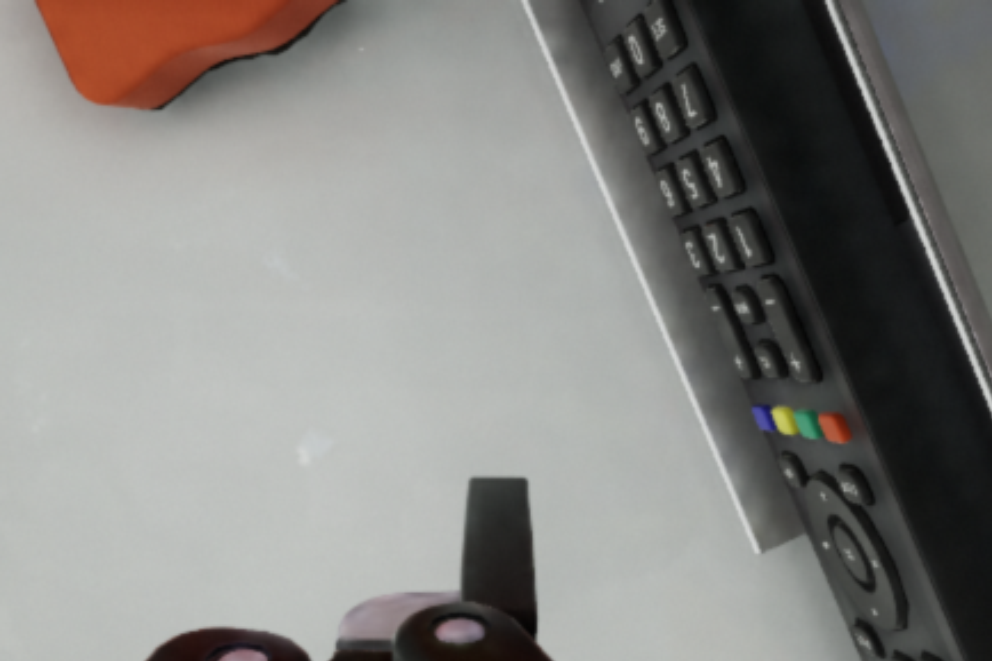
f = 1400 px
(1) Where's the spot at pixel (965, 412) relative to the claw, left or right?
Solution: right
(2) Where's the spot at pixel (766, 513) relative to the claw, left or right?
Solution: right
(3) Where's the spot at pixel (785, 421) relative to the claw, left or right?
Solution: right
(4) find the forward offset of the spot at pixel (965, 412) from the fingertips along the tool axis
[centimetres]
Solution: 3.8 centimetres
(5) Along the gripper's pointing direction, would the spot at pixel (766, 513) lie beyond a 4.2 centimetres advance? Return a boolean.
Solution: true
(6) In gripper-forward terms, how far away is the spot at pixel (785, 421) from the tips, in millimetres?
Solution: 60 millimetres
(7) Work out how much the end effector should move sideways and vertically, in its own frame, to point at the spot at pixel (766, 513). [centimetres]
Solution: 1.7 centimetres right / 3.0 centimetres down
